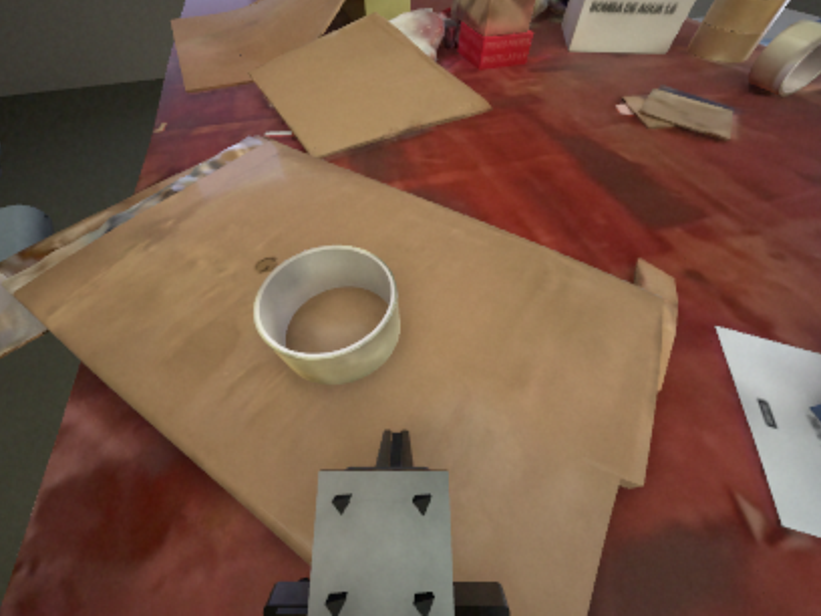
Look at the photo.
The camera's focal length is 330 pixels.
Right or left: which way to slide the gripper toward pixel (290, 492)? Left, I think.
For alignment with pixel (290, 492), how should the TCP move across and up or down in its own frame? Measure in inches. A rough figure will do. It's 2 in to the left and 1 in down.
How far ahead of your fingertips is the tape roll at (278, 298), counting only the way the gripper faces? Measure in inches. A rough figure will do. About 2 in along the axis.
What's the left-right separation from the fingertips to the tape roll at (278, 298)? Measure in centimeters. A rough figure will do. Just about 8 cm to the left.
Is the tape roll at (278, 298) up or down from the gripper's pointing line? You'd move up.
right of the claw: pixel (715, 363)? yes
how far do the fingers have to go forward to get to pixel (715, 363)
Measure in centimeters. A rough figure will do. 9 cm more.
